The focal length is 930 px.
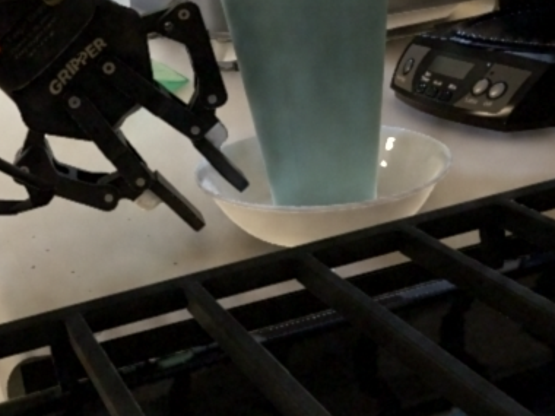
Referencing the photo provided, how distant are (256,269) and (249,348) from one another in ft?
0.216

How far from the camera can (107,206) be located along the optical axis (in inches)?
19.35

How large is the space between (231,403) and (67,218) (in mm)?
211

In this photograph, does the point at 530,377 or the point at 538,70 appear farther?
the point at 538,70

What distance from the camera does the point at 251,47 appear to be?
474 mm

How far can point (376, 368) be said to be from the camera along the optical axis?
0.426 m

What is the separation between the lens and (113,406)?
310 millimetres

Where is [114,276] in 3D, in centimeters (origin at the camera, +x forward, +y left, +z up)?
(48.3, 8.5, -3.6)

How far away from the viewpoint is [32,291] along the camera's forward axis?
473 mm

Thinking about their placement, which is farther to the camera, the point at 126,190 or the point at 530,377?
the point at 126,190

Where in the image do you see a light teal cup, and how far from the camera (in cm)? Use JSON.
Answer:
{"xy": [313, 108], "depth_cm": 47.8}

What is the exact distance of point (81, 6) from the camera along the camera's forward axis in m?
0.439

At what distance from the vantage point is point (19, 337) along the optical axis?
0.360 meters

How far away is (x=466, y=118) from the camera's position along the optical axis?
65.9 cm

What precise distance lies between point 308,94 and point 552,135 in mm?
227

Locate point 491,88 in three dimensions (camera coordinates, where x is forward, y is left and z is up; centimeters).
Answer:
(64.7, -13.8, 8.1)

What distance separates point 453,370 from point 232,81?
569mm
